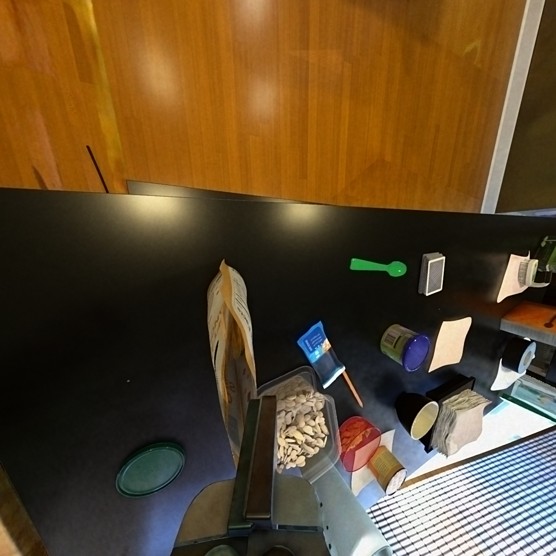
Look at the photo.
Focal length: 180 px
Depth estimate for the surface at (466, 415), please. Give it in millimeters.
Looks like 545 mm.
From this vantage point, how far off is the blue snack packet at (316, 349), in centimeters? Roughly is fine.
Maybe 34 cm.
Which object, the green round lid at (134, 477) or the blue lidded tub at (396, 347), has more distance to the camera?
The farther one is the blue lidded tub.
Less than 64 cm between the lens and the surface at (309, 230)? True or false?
true
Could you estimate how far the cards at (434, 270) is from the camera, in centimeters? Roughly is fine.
It's 43 cm away.
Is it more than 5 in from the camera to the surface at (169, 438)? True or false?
true
